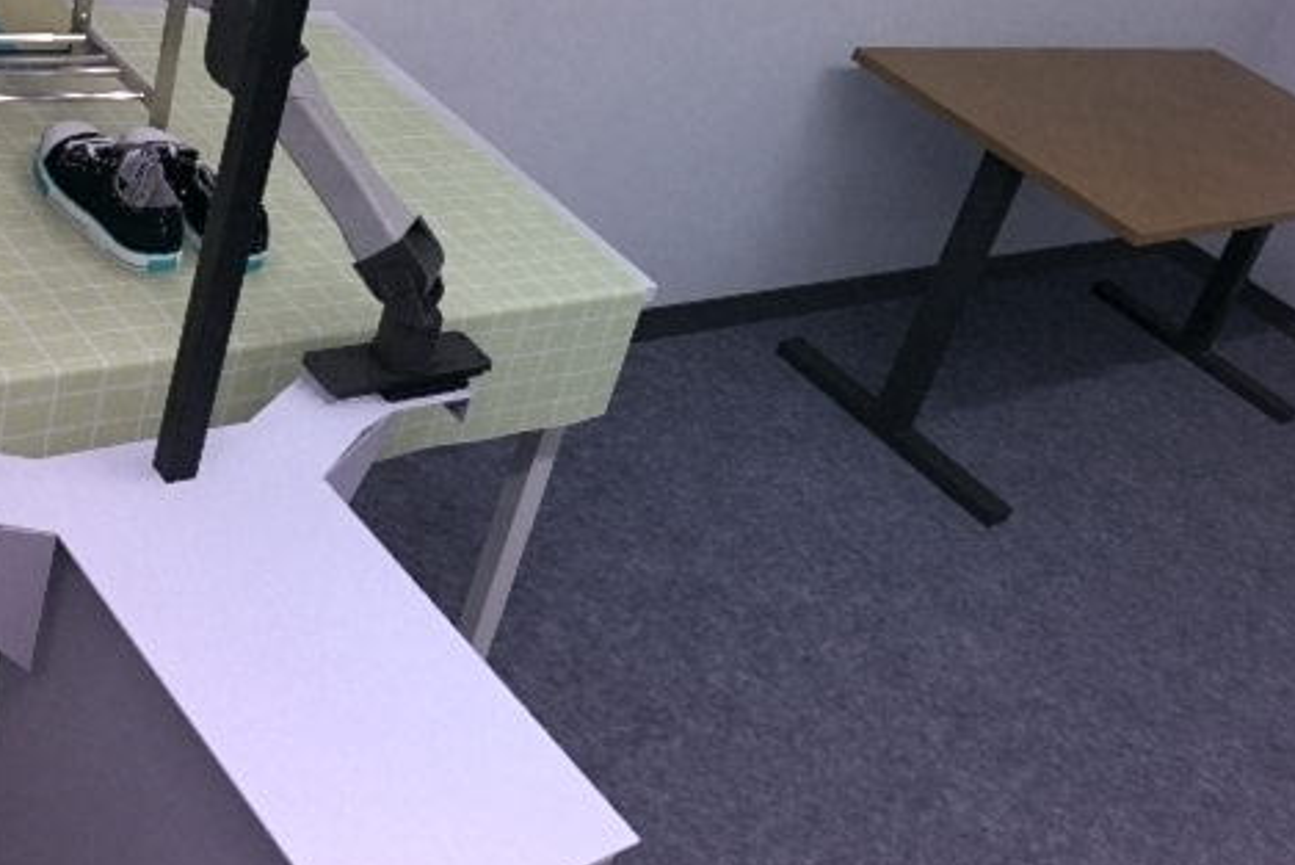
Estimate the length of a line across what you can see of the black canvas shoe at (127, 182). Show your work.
True size ≈ 11.5 cm
Edge pixels: (83, 231), (157, 151)
Size in the image = √((157 - 83)² + (231 - 151)²) = 109 px
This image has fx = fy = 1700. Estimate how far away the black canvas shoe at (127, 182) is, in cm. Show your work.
Distance from the camera = focal length · true size / size in the image = 1700 · 11.5 / 109 = 179.4 cm
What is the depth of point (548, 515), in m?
2.963
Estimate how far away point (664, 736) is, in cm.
257.1
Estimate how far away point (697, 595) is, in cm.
290.7
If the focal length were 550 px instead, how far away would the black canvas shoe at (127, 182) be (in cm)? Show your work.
Distance from the camera = focal length · true size / size in the image = 550 · 11.5 / 109 = 58.0 cm
